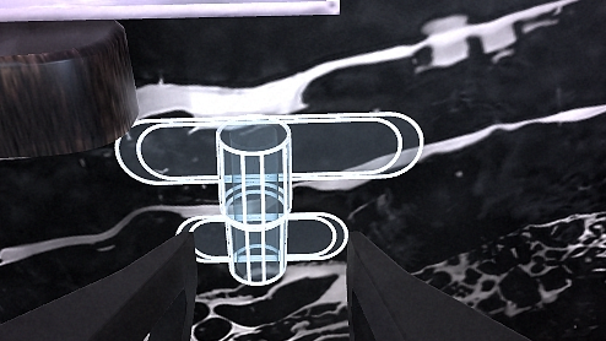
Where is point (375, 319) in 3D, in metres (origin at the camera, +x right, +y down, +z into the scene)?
(0.012, 0.025, 0.105)

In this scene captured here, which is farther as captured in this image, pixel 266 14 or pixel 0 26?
pixel 0 26

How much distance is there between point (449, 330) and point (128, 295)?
5.0cm

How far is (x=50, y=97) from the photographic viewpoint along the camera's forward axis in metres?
0.13

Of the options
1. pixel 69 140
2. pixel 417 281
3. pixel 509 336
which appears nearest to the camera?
pixel 509 336

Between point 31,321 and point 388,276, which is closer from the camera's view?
point 31,321

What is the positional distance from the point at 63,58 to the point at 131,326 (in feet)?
0.19

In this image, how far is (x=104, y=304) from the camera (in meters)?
0.10

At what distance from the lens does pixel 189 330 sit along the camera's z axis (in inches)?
5.54

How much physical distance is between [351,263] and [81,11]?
75mm

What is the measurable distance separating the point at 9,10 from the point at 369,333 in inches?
3.61

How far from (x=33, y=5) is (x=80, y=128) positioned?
41mm

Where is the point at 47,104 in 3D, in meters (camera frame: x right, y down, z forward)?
(-0.053, -0.013, 0.128)

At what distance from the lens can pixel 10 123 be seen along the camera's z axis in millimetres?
130

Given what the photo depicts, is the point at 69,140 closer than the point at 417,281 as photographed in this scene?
No

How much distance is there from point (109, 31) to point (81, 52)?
0.47 inches

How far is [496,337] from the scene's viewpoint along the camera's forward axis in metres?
0.08

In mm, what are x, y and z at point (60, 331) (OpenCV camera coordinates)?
(-33, 22, 85)

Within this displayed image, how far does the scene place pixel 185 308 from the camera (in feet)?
0.45

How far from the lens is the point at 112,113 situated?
0.14 metres

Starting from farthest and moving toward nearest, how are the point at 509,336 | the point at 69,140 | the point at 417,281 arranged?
the point at 69,140 → the point at 417,281 → the point at 509,336

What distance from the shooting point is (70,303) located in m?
0.10

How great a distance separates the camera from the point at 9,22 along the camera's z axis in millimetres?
147
